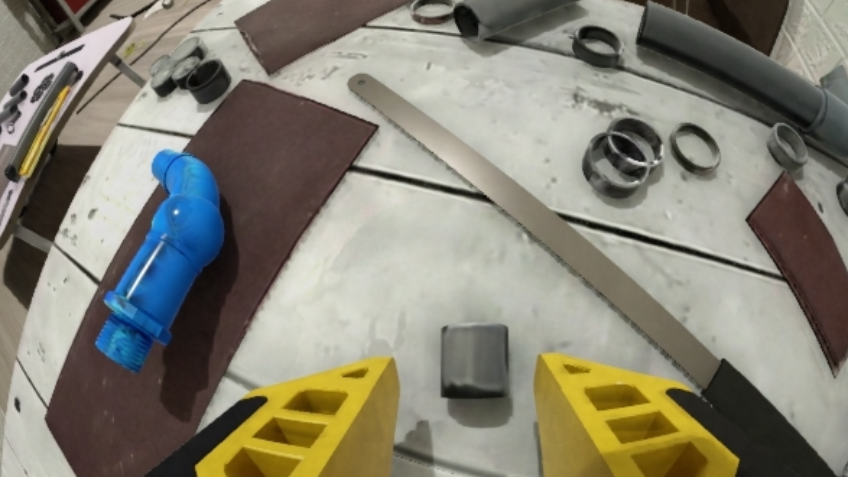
what's the in-plane offset to the blue pipe fitting from the tool tip's line
Options: left: 0.11 m, up: 0.02 m | right: 0.11 m, up: 0.02 m
left: 0.11 m, up: 0.02 m

Would you say the end effector should go up or down, in its camera view, to point directly at the brown sandpaper sheet seen at x=299, y=10?
Options: up | down
up

Would moving the gripper 0.2 m in its pointing direction leave it still before the gray ring seen at x=616, y=59?
Options: No | Yes
No

Is the arm lined up on the gray ring seen at x=616, y=59, give or take 0.05 m?
Options: Yes | No
No

how far left or right do the fingers have to go to be in line with the gray pipe seen at x=824, y=109
Options: right: 0.22 m | left: 0.22 m
right: 0.22 m

Tell me the horizontal and vertical moves to align the end effector with the small brown sandpaper seen at x=809, y=265.
Options: right: 0.17 m, up: 0.01 m | left: 0.17 m, up: 0.01 m
right: 0.17 m, up: 0.01 m

How close are the fingertips to the short gray pipe seen at x=476, y=372, distance-wise?
Options: 0.01 m | 0.03 m | 0.02 m
0.01 m

Is the gripper to the left of the brown sandpaper sheet seen at x=299, y=10 in the image?
Options: No | Yes
No

